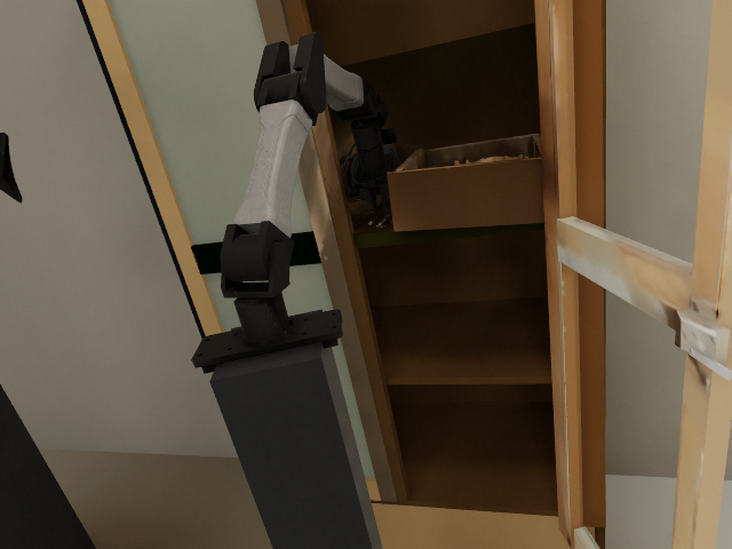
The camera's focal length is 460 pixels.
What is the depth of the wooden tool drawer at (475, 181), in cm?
86.6
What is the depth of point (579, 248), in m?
0.753
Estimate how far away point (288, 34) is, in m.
0.874
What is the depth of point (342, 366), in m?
1.176
